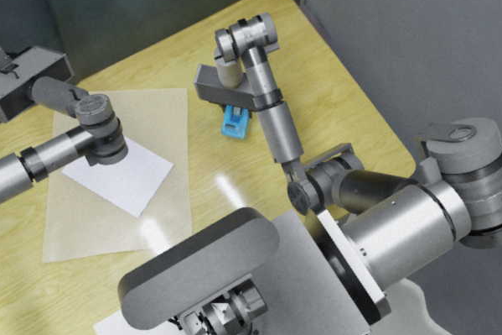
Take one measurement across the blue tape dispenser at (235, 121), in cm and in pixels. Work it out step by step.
Real span ≈ 5.5 cm
Opposite edges: (223, 119), (247, 124)
Span in the image = sqrt((247 - 223)^2 + (124 - 119)^2) = 25 px
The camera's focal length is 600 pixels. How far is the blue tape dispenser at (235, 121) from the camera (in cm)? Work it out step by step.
Distance from the camera = focal length * real span / span in the image = 600 * 5.5 / 25 = 132.0 cm
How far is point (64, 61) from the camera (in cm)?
102.8
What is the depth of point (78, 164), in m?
1.37
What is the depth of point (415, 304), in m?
2.00
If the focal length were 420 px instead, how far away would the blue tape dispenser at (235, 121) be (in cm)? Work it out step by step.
Distance from the camera = focal length * real span / span in the image = 420 * 5.5 / 25 = 92.4 cm
